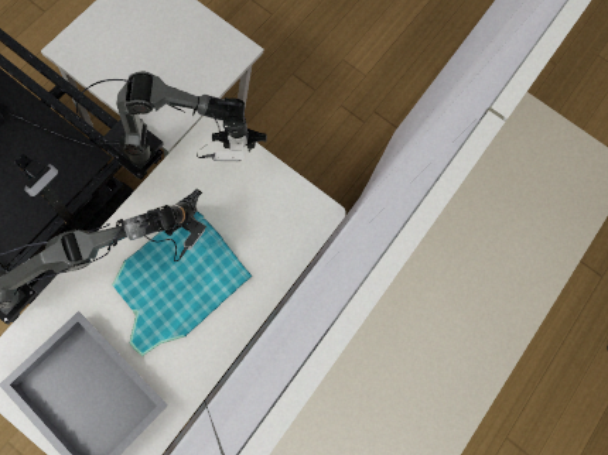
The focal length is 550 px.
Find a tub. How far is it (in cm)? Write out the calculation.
Pixel: (78, 366)
Edge pixels: (37, 349), (128, 446)
Apparent size = √((128 − 37)² + (446 − 349)²) = 133 px
True size ≈ 38.0 cm
Distance = focal length × true size ÷ apparent size = 550 × 38.0 ÷ 133 = 157.1 cm
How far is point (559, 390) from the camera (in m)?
2.485
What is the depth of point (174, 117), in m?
1.929
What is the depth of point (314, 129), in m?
2.781
